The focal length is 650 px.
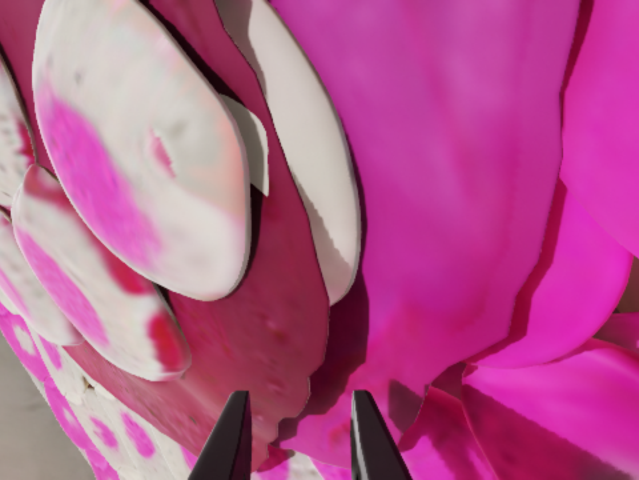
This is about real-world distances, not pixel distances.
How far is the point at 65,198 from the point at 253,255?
70mm

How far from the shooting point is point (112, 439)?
413 millimetres

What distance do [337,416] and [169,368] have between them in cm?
5.7

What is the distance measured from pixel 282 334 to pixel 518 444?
0.182 ft

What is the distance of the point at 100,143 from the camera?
0.134 m

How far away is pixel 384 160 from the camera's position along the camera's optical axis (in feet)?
0.380

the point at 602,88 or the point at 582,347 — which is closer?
the point at 602,88

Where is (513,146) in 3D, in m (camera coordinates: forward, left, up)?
(0.095, -0.028, 0.014)

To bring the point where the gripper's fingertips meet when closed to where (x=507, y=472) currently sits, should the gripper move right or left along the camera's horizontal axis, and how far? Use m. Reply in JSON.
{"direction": "right", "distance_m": 0.045}

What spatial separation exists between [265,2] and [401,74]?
3.1 centimetres

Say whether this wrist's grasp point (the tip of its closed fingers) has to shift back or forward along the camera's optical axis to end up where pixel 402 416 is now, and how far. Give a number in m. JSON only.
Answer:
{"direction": "forward", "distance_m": 0.020}

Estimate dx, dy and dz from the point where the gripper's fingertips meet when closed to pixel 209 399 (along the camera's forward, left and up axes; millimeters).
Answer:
(82, 33, -19)

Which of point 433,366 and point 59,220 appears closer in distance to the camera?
point 433,366

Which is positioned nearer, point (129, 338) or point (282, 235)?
point (282, 235)

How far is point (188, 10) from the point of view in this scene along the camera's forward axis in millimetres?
117

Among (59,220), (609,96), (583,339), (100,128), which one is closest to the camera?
(609,96)

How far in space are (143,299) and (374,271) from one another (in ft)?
0.254

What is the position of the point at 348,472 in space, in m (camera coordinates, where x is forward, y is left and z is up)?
(0.199, -0.009, -0.071)

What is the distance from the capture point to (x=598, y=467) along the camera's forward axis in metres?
0.123

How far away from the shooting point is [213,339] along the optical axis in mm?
176

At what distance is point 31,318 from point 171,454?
99mm

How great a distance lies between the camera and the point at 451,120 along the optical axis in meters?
0.101

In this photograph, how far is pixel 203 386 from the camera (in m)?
0.205

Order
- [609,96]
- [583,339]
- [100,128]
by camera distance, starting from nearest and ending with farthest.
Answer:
[609,96] < [583,339] < [100,128]

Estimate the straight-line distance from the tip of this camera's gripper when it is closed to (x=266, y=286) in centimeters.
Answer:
2.7

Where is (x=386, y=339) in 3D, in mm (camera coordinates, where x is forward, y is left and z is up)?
(140, -14, -21)

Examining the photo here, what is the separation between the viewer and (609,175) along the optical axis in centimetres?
8.6
